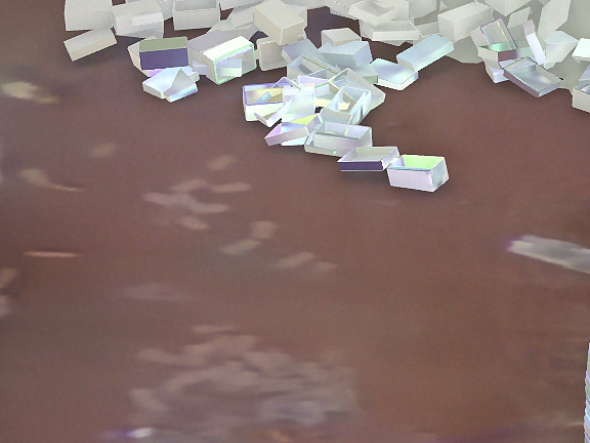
the point at (x=552, y=53) z distance from camera (centimeters): 133
real distance the point at (x=537, y=86) to the point at (x=460, y=22) (centimeters): 6
range to the point at (x=460, y=22) (centimeters): 135
distance between the point at (x=483, y=28) and the point at (x=339, y=30) (centimeters): 9
